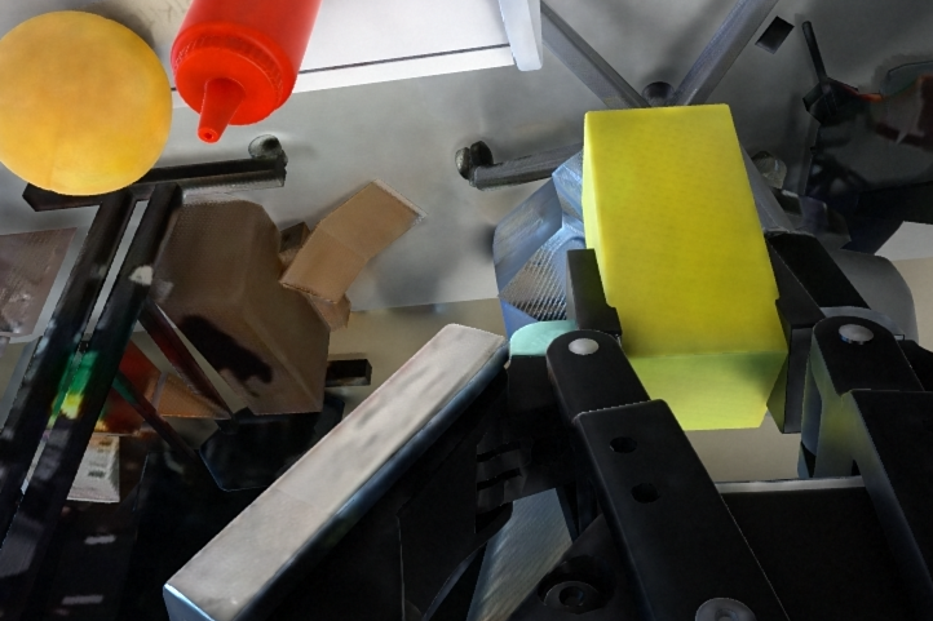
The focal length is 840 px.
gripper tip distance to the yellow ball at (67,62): 22.9 centimetres
